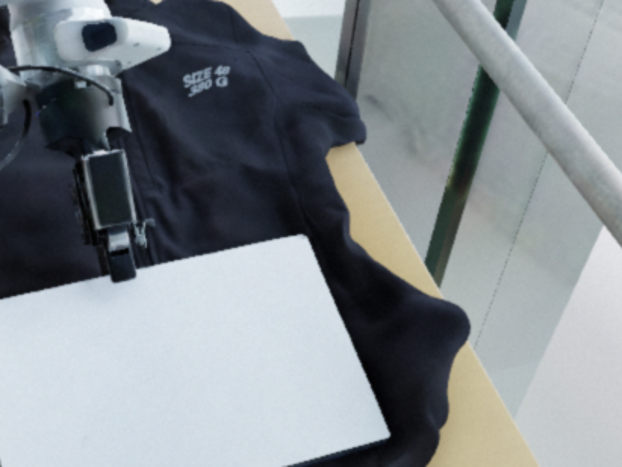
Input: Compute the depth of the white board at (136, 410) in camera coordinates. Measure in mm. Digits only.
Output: 795
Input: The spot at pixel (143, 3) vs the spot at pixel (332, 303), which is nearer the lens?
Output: spot at pixel (332, 303)
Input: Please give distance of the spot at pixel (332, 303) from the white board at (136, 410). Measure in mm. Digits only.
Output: 194
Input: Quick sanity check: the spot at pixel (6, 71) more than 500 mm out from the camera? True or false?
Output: True.
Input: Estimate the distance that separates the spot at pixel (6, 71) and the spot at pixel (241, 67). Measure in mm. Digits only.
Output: 326
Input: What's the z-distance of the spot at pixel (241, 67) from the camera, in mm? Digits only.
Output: 1071
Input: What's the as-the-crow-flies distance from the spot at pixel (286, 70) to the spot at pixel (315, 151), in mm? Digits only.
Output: 140
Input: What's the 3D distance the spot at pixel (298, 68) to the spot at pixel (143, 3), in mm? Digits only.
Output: 187
